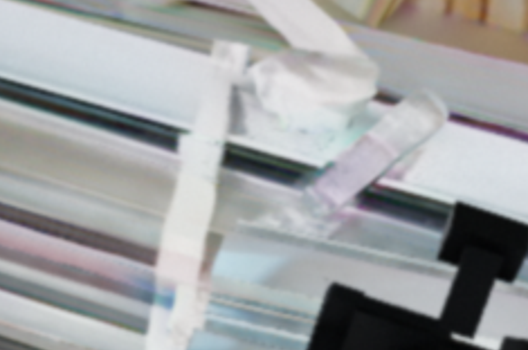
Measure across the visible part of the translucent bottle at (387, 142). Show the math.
Real span ≈ 14.0 cm
Edge pixels: (314, 203), (440, 100)
Apparent span = √((440 - 314)² + (203 - 100)²) = 163 px
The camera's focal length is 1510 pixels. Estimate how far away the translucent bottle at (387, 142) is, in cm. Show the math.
Distance from the camera = focal length · real span / apparent span = 1510 · 14.0 / 163 = 129.7 cm
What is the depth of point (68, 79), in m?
1.332
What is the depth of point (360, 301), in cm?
81.4
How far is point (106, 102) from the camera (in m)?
1.323
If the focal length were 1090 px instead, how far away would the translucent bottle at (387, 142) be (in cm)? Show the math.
Distance from the camera = focal length · real span / apparent span = 1090 · 14.0 / 163 = 93.6 cm
